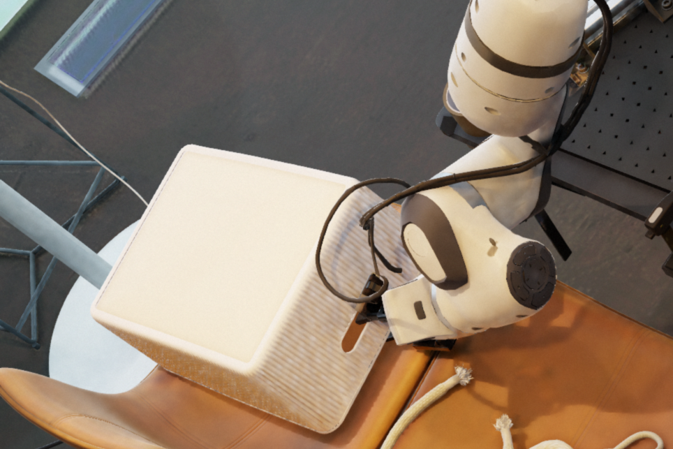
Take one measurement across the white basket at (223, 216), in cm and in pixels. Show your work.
Actual size ≈ 32.7 cm
Opposite edges: (205, 386), (318, 169)
Size in the image = √((318 − 205)² + (386 − 169)²) = 245 px
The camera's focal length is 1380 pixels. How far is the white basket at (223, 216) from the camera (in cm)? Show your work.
Depth = focal length × actual size ÷ size in the image = 1380 × 32.7 ÷ 245 = 184.2 cm
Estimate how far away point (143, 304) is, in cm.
177.9
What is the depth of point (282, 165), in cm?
175.3
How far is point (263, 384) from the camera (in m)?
1.620
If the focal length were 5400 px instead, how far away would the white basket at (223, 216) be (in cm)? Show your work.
Depth = focal length × actual size ÷ size in the image = 5400 × 32.7 ÷ 245 = 720.7 cm
